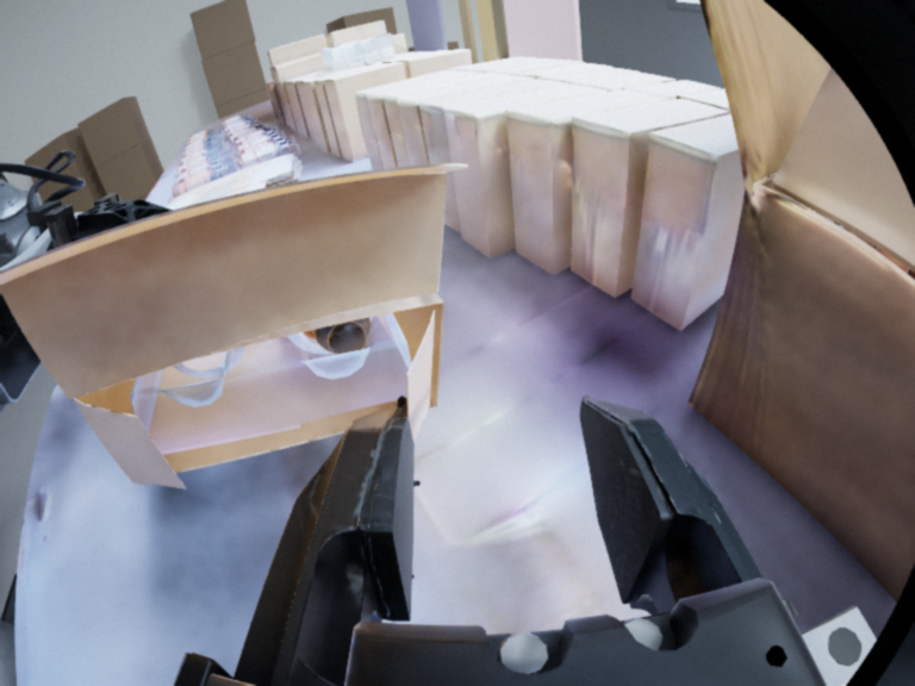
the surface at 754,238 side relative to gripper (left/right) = right
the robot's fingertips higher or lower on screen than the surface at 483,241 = lower
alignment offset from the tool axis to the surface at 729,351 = right: 8.5 cm and up: 0.5 cm
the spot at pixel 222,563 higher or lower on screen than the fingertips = lower
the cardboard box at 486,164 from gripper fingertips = 15.4 cm
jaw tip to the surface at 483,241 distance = 16.1 cm
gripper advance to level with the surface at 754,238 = 1.1 cm
